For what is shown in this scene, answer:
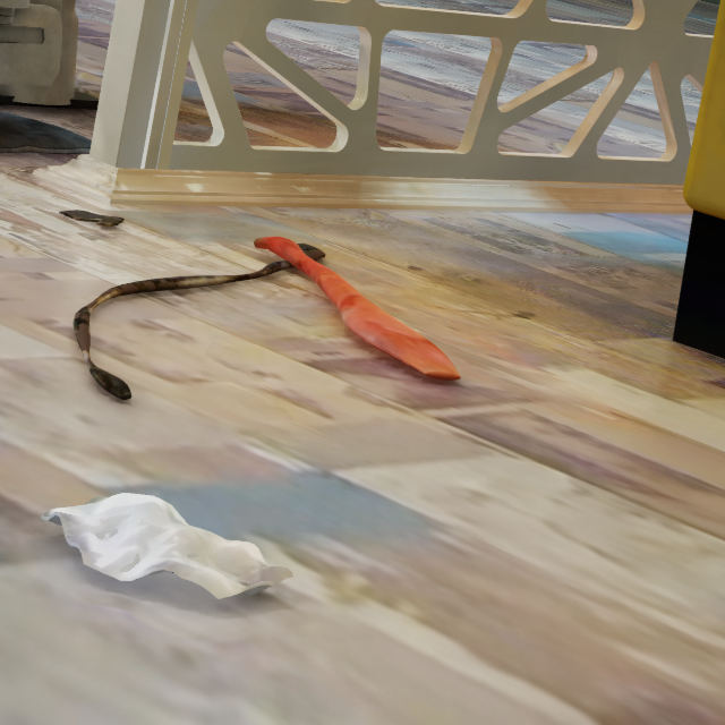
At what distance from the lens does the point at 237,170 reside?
236.9cm

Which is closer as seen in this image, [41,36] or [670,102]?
[41,36]

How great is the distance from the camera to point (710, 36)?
2823mm

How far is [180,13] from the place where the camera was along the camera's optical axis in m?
2.251

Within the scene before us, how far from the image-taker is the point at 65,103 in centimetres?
266.4

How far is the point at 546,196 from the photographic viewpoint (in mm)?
2655

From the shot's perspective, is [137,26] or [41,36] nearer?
[137,26]

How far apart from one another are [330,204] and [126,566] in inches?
46.68

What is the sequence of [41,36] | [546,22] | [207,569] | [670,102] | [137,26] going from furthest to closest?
[670,102]
[546,22]
[41,36]
[137,26]
[207,569]

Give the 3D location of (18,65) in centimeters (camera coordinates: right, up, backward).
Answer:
(-31.5, 27.2, -241.8)

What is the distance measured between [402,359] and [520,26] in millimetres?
850

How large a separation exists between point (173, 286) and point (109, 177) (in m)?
0.356

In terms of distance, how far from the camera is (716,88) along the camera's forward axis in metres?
2.047

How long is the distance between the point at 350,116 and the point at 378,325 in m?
0.619

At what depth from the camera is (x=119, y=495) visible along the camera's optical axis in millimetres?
1312

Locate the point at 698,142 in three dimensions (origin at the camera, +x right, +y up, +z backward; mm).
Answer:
(262, 172, -2062)

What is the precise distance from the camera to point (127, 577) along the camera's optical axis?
1.245m
